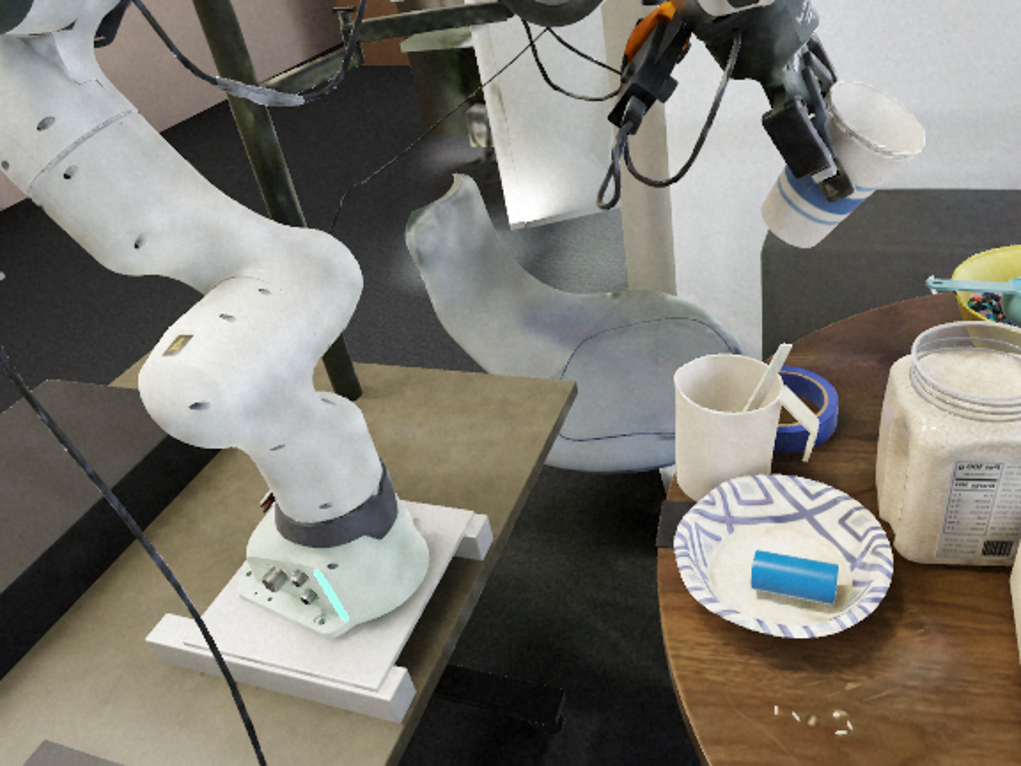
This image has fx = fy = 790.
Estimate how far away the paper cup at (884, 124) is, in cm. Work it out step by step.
Physical size: about 8.4 cm
Endpoints: (830, 88), (921, 149)
Size in pixels = sqrt((921 - 830)^2 + (149 - 88)^2) = 110 px
Distance = focal length * physical size / size in pixels = 790 * 8.4 / 110 = 60.3 cm
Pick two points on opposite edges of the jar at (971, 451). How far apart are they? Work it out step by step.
Physical size: about 17.1 cm
Endpoints: (967, 563), (976, 321)
Size in pixels = sqrt((976 - 967)^2 + (563 - 321)^2) = 242 px
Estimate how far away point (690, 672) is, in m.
0.531
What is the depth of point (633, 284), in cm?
239.0
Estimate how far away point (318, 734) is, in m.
0.813
